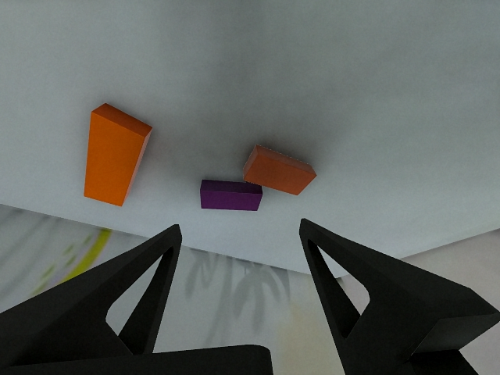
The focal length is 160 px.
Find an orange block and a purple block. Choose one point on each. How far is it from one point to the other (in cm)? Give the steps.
Orange block: pixel (117, 161), depth ≈ 11.4 cm
Purple block: pixel (212, 189), depth ≈ 14.5 cm
Offset in the image plane ≈ 6.4 cm
Depth offset = 14.5 - 11.4 = 3.1 cm
Distance = sqrt(offset in the image plane^2 + depth offset^2) = sqrt(6.4^2 + 3.1^2) = 7.1 cm
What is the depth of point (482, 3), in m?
0.081
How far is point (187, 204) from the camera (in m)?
0.177
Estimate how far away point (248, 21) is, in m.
0.080
